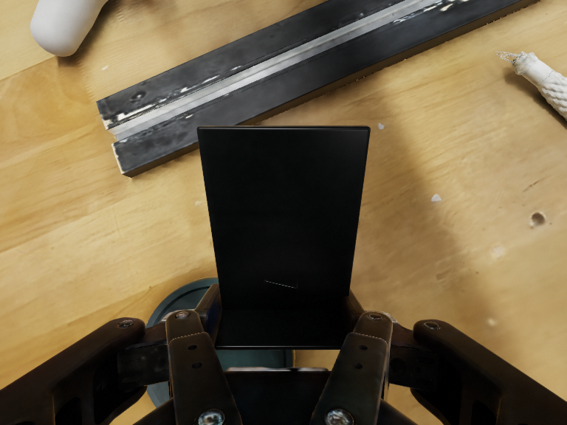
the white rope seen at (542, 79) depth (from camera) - 21.7 cm.
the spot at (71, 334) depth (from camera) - 23.0 cm.
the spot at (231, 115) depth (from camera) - 23.0 cm.
